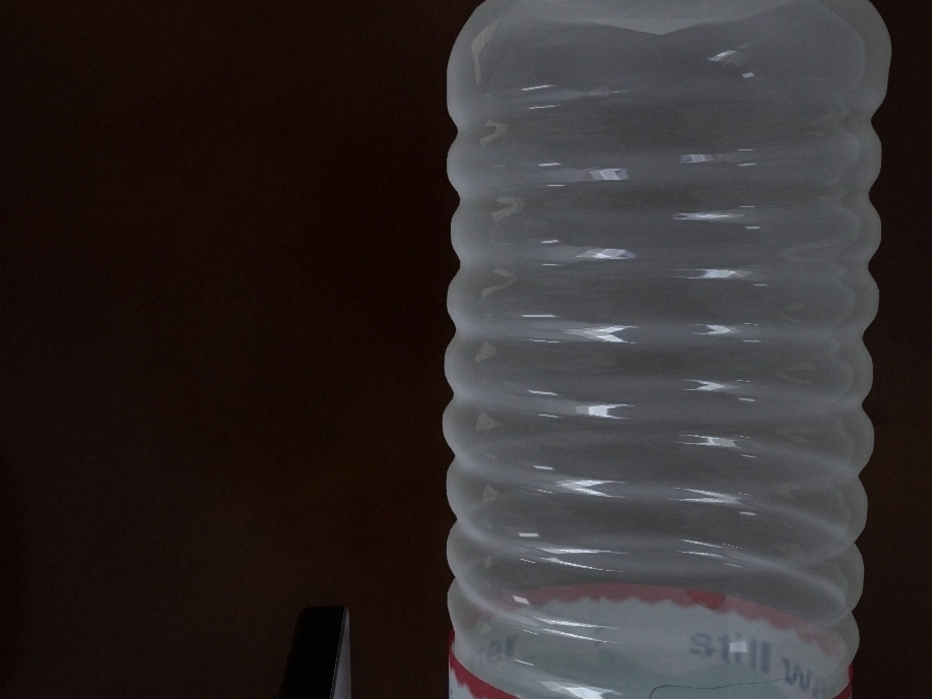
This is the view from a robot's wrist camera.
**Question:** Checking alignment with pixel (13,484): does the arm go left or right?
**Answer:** The answer is left.

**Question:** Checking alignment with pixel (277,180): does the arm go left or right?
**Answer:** The answer is left.

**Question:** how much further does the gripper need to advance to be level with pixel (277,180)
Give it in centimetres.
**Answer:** That'd be 4.4 cm.

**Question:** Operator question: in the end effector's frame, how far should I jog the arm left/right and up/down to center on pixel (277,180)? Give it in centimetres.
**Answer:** It's 5.8 cm to the left and 6.6 cm up.

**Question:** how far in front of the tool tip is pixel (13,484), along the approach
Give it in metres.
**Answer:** Something like 0.037 m.

